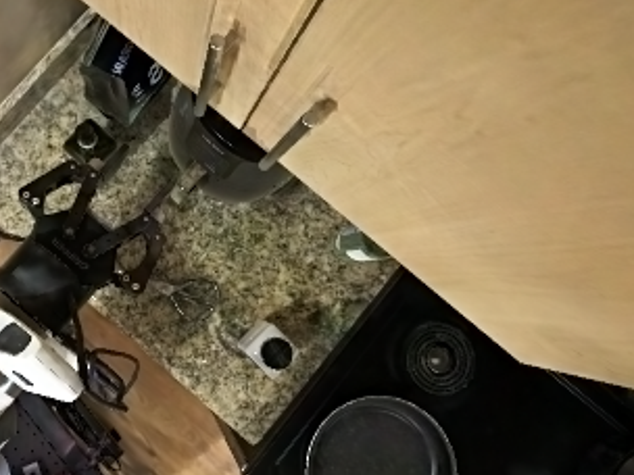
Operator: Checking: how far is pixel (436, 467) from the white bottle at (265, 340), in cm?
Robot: 41.8 centimetres.
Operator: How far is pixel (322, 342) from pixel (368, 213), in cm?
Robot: 69.6 centimetres.
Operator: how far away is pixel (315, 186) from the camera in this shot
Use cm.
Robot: 71.6 centimetres.
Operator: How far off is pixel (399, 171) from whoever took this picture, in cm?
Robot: 53.8 centimetres.
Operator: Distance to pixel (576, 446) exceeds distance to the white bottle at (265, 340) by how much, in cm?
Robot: 25.6 centimetres.
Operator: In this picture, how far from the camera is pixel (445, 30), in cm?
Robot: 34.6 centimetres.
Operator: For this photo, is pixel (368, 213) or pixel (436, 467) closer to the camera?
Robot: Pixel (368, 213).
